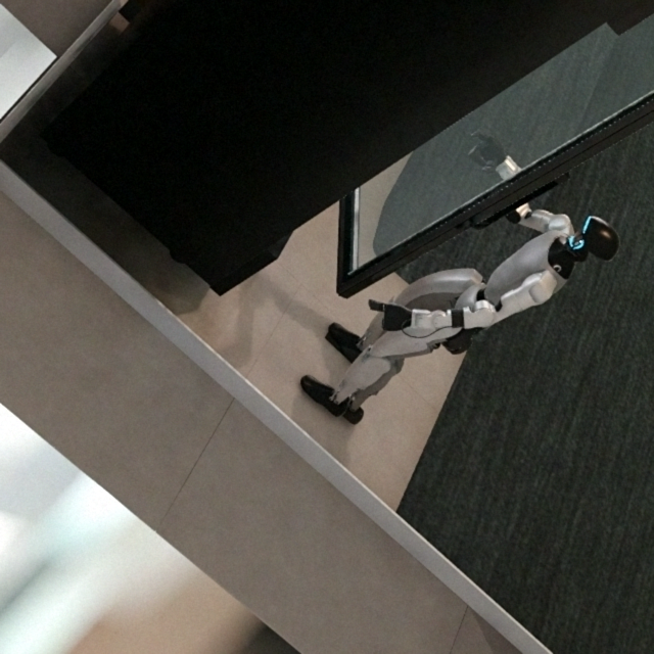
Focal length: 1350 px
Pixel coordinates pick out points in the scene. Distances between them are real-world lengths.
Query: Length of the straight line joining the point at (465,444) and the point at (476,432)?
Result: About 0.09 meters.
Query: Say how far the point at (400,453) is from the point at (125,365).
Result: About 1.18 meters.
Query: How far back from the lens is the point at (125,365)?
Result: About 4.41 meters.
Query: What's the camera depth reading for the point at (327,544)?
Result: About 4.67 meters.
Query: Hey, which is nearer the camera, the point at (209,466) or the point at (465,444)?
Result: The point at (209,466).
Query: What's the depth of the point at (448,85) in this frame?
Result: About 3.64 meters.
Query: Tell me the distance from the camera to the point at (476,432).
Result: About 5.34 meters.
